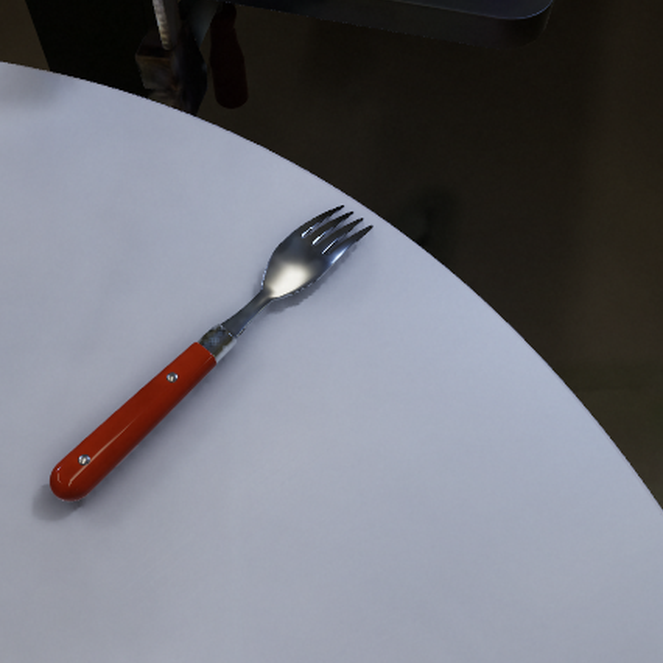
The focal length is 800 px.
How far does the point at (x=268, y=173) lie from the point of view of this shot? Use a full sentence. Answer: The point at (x=268, y=173) lies at roughly 0.414 m from the camera.
Which one is closer up, the point at (x=411, y=58) or the fork seen at (x=161, y=394)? Use a full sentence. Answer: Of the point at (x=411, y=58) and the fork seen at (x=161, y=394), the shallower in depth is the fork seen at (x=161, y=394).
I'd like the distance from the camera to the point at (x=173, y=576). Use a full sentence. Answer: The estimated depth of the point at (x=173, y=576) from the camera is 0.313 m.
Which is more close to camera, the point at (x=307, y=49) or the point at (x=189, y=117)? Use a full sentence. Answer: Between the point at (x=307, y=49) and the point at (x=189, y=117), the lens is nearest to the point at (x=189, y=117).
At what distance from the camera does the point at (x=570, y=470) appear? Tell me briefly. Answer: The point at (x=570, y=470) sits 0.342 m from the camera.
From this vantage point, how far off is the point at (x=529, y=380)? Use a full sentence. Answer: From the viewpoint of this photo, the point at (x=529, y=380) is 0.362 m away.
